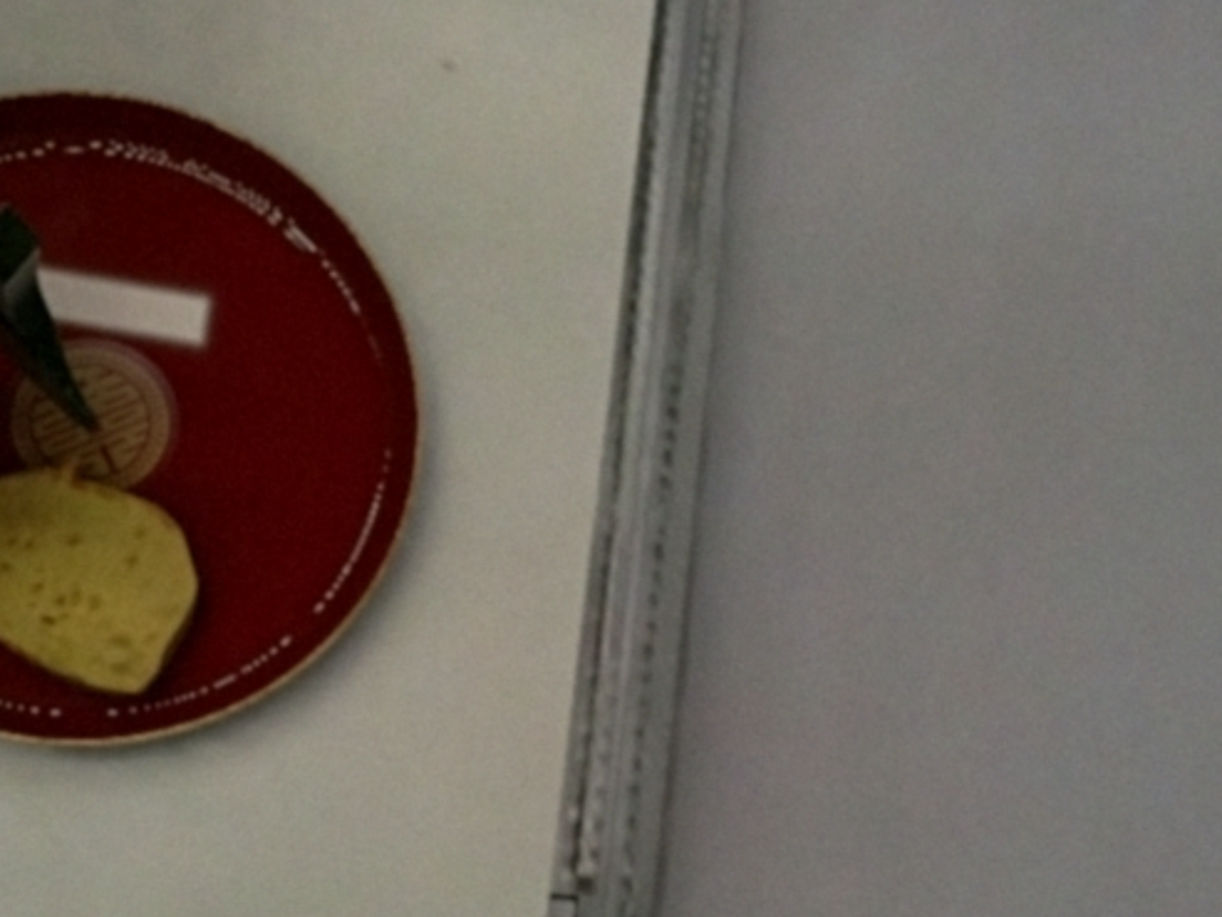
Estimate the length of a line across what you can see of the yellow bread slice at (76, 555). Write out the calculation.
Actual size ≈ 8.3 cm
Opposite edges: (18, 654), (116, 490)
Apparent size = √((116 - 18)² + (654 - 490)²) = 191 px
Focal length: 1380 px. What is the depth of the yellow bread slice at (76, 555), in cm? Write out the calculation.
Depth = focal length × actual size / apparent size = 1380 × 8.3 / 191 = 60.0 cm
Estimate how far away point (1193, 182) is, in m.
0.38
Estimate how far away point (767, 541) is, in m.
0.65
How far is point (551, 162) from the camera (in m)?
0.71
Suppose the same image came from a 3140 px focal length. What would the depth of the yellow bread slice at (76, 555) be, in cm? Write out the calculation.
Depth = focal length × actual size / apparent size = 3140 × 8.3 / 191 = 136.5 cm
